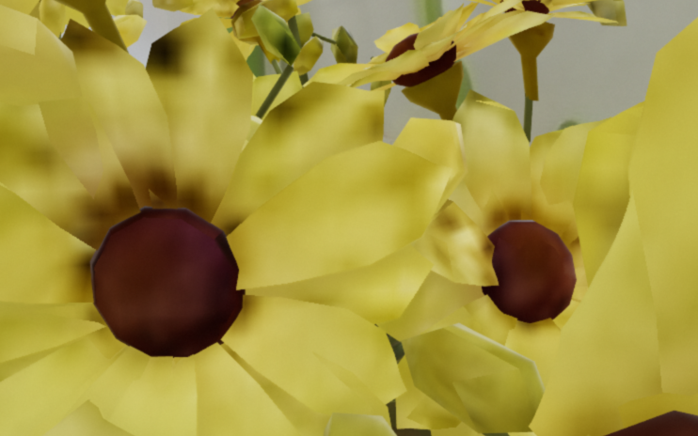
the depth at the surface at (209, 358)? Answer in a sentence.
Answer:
The depth is 1.3 in.
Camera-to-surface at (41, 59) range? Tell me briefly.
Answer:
1.0 in, roughly.
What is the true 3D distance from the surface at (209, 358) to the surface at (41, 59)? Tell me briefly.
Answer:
Estimated: 0.8 in.
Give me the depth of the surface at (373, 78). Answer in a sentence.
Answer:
That's 2.9 in.
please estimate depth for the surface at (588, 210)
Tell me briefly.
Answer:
Around 0.7 in.
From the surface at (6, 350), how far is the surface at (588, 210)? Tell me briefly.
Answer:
About 1.5 in apart.
